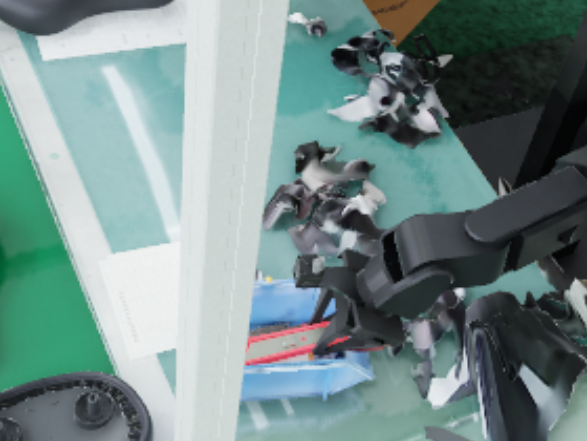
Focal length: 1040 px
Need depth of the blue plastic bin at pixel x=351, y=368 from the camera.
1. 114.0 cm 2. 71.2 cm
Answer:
1
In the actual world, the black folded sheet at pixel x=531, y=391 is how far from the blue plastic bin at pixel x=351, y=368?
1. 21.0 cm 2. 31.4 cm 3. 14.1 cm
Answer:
1
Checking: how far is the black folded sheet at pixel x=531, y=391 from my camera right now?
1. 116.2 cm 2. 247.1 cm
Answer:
1
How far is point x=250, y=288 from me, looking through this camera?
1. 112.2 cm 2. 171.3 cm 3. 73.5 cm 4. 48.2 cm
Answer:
3
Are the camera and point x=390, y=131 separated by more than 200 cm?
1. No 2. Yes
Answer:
1
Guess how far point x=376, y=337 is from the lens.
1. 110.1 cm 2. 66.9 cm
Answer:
1
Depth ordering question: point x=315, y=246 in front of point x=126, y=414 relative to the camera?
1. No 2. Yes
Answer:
1
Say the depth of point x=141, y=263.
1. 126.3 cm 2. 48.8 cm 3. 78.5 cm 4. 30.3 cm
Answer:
1
